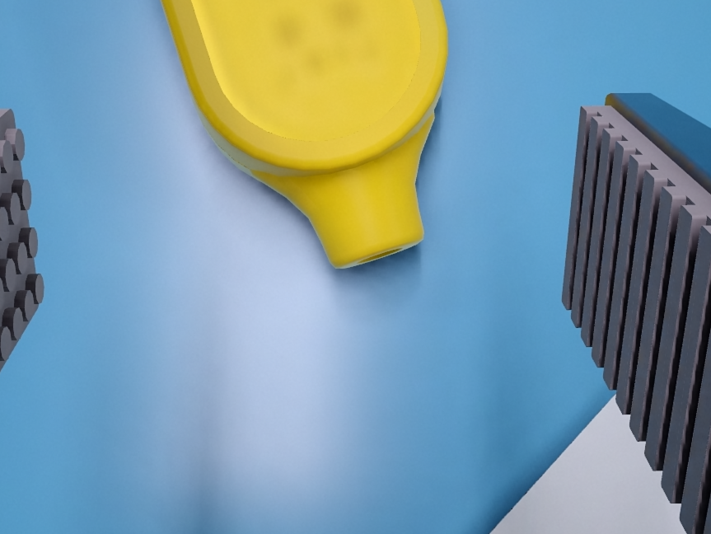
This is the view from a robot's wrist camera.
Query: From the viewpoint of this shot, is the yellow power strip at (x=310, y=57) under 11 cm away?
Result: No
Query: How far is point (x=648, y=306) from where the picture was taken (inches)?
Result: Around 3 in.
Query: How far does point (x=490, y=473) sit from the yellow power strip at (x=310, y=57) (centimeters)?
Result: I get 10 cm.
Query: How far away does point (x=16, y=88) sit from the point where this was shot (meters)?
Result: Point (x=16, y=88) sits about 0.23 m away.
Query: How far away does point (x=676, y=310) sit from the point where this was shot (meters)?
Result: I'd estimate 0.07 m.
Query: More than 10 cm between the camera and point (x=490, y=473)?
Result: Yes
